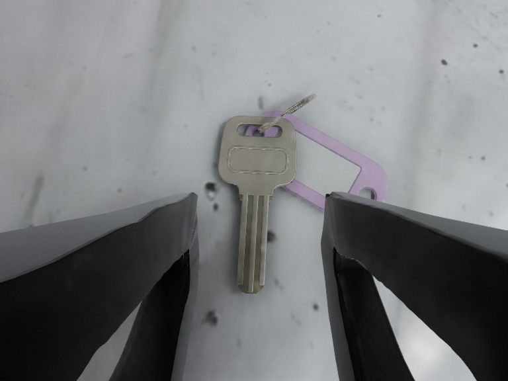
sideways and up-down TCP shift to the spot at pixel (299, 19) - Right by 14 mm and up by 36 mm.
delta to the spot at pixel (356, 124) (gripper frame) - Right by 32 mm, up by 5 mm and forward by 53 mm.
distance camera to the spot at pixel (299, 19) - 140 mm.
